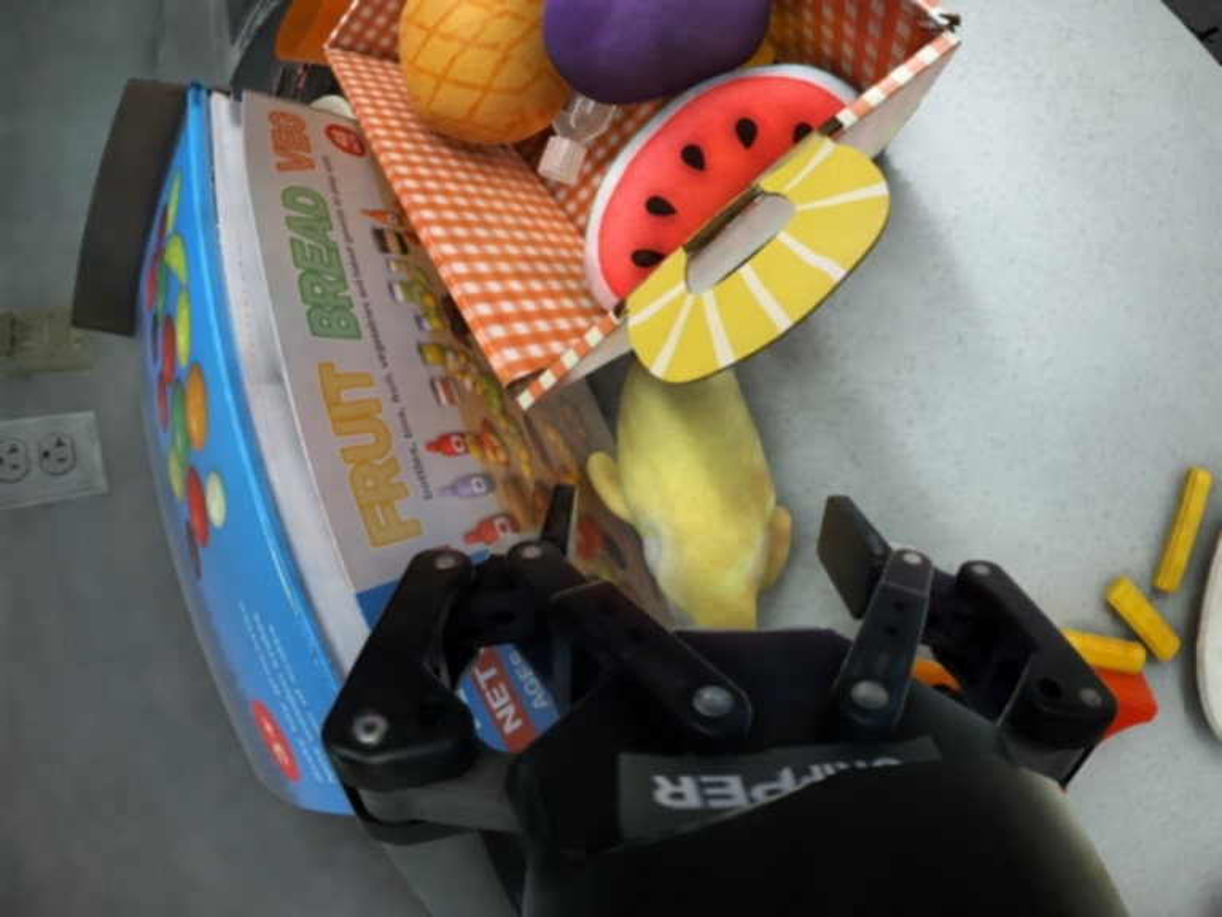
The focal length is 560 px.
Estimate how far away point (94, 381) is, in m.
0.301
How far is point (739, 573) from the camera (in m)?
0.197
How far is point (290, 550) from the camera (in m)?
0.129
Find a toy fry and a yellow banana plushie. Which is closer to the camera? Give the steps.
Toy fry: at (1160, 640), depth ≈ 14.3 cm
Yellow banana plushie: at (704, 572), depth ≈ 19.7 cm
Depths: 14.3 < 19.7
Closer to the camera: toy fry
